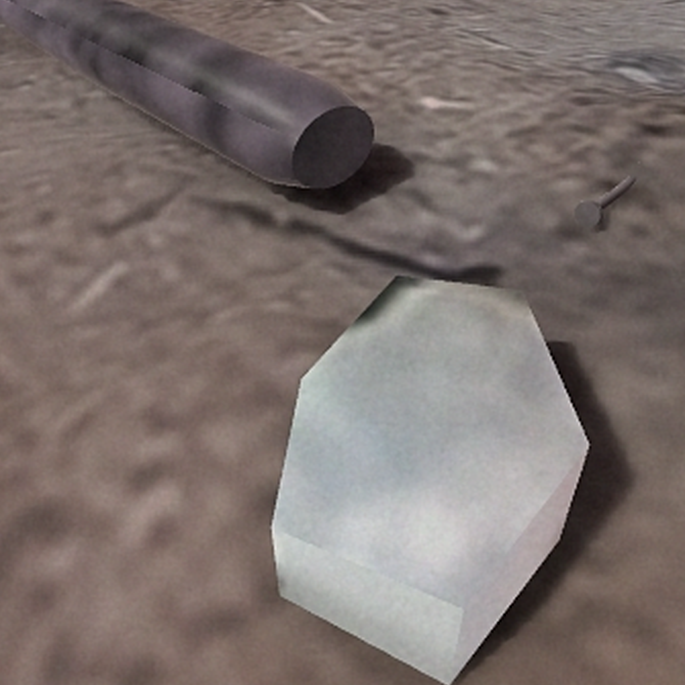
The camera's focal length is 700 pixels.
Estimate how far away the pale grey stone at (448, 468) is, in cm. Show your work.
Physical size ~ 3.3 cm
Endpoints: (298, 388), (561, 529)
Size in the image = sqrt((561 - 298)**2 + (529 - 388)**2) = 298 px
Depth = focal length * physical size / size in the image = 700 * 3.3 / 298 = 7.8 cm
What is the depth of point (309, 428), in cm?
7.7
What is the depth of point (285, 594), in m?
0.075
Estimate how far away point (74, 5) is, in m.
0.179
